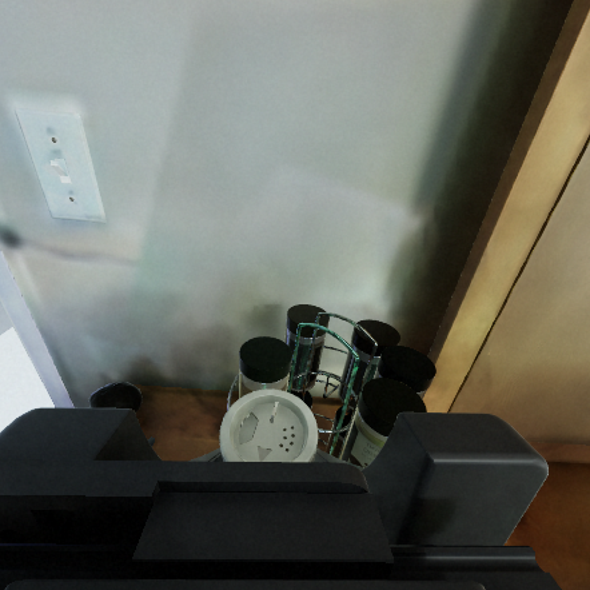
Need to know the nearer one: the wire spice rack seen at column 351, row 322 or the point at column 87, row 554.
=> point at column 87, row 554
Need to know the nearer one: the point at column 361, row 76 or the point at column 582, row 481.
=> point at column 361, row 76
Checking: how far is the point at column 523, row 278 from my camera right now in centimetres? Digits only.
=> 30.2
What's the range from the camera to the point at column 493, row 227 in centimetres? Digits only.
=> 28.3
Tell me the distance between the camera and the point at column 582, row 276. (Unit: centimetres) Digits only.
=> 30.6
Say whether the point at column 437, row 20 is located less than 40 centimetres from the camera that shot this. Write 1 for yes and 0 for no.
=> 1
